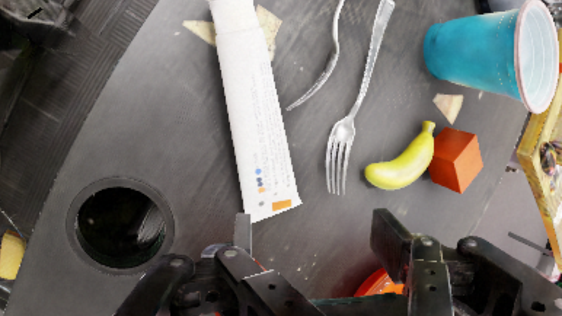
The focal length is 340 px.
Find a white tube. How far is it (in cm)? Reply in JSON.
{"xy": [267, 171], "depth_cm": 25.8}
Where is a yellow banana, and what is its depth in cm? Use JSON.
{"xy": [398, 176], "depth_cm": 29.4}
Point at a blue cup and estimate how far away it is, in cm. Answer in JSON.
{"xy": [462, 57], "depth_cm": 25.8}
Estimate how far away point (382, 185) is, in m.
0.299
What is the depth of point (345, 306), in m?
0.088
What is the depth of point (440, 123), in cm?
34.0
